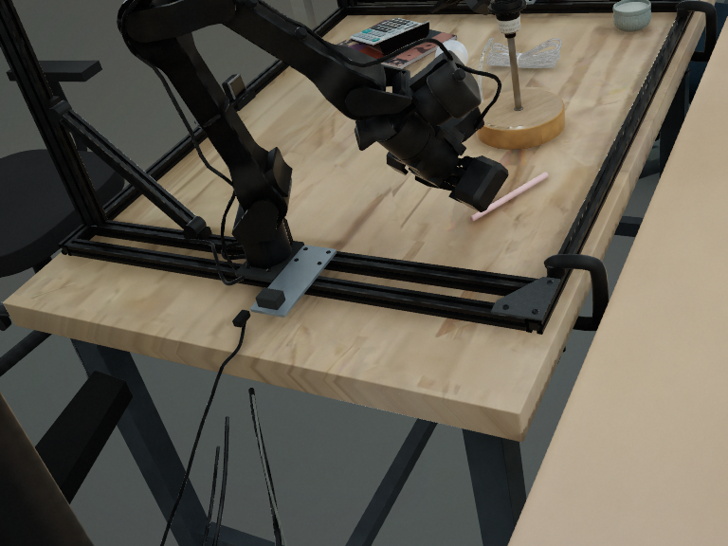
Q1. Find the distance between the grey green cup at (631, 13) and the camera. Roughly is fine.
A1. about 155 centimetres

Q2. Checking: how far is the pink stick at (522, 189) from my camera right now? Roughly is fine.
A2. about 121 centimetres

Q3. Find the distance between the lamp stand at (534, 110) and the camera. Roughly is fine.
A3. about 133 centimetres

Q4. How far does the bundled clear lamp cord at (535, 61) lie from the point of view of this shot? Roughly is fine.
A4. about 150 centimetres

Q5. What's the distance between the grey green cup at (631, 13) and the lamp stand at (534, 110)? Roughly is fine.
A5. about 37 centimetres

